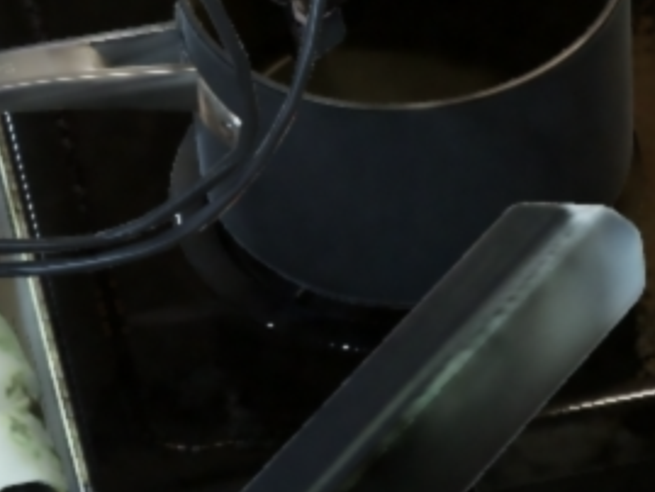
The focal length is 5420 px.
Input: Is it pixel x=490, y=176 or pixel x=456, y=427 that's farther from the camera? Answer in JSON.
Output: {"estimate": "pixel x=490, y=176"}
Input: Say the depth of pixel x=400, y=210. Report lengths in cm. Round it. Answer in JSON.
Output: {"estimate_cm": 204}
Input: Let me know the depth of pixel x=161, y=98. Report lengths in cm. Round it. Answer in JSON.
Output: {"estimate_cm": 206}
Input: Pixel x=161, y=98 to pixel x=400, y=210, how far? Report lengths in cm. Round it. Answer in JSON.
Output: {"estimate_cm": 10}
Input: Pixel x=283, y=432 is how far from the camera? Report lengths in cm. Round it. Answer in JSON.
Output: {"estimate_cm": 205}
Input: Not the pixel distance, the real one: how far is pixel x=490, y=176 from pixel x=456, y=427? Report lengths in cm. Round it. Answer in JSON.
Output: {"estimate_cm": 59}
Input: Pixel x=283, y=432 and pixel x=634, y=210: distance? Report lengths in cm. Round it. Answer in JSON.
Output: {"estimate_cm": 18}
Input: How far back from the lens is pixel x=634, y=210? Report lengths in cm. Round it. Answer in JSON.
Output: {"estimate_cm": 213}
